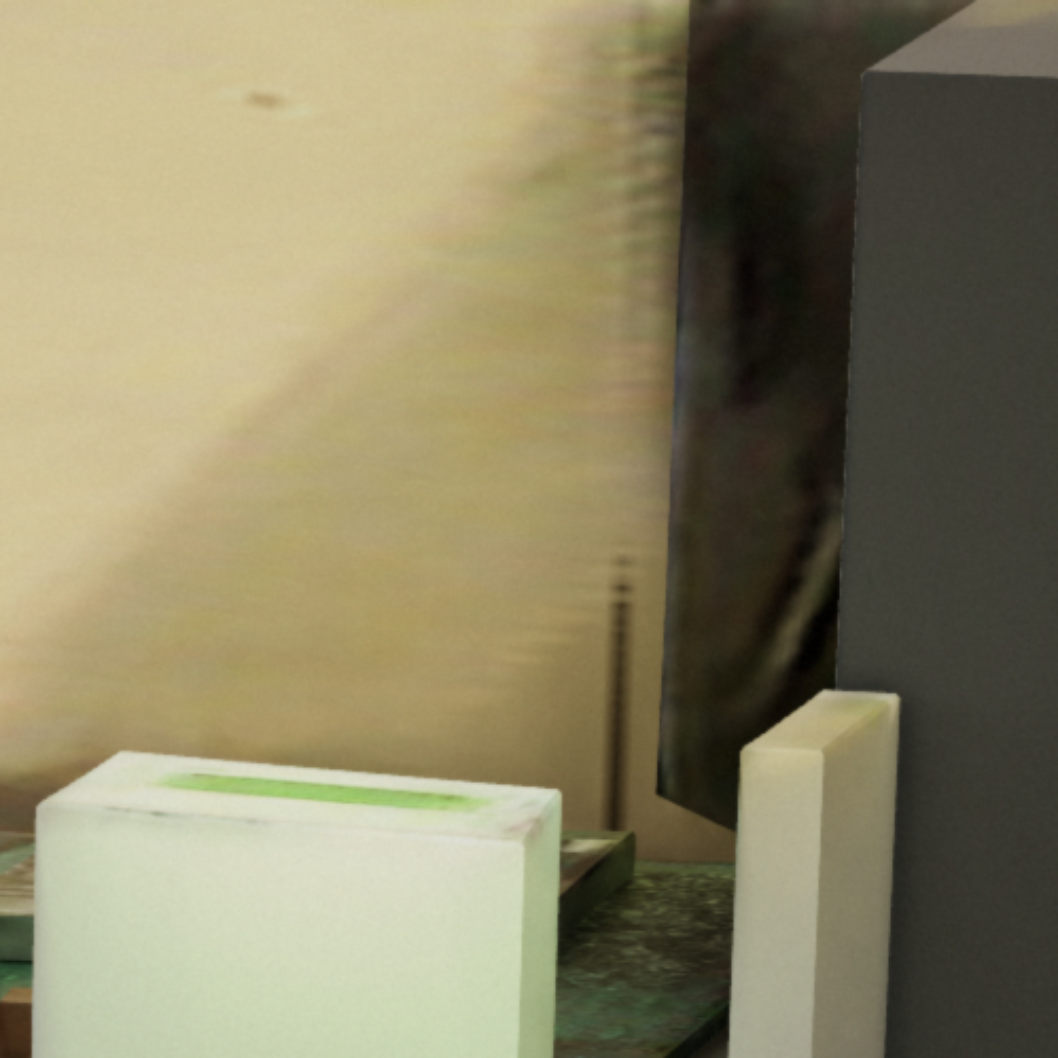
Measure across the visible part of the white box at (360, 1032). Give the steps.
True span ~ 16.3 cm
Opposite edges: (31, 1003), (552, 1049)
Apparent span = sqrt((552 - 31)**2 + (1049 - 1003)**2) = 523 px
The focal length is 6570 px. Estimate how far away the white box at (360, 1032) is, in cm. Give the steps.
Depth = focal length * true span / apparent span = 6570 * 16.3 / 523 = 204.8 cm
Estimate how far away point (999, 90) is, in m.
2.103
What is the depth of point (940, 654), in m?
2.143
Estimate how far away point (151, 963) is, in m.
2.034
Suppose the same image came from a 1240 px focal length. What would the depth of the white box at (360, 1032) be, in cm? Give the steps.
Depth = focal length * true span / apparent span = 1240 * 16.3 / 523 = 38.6 cm
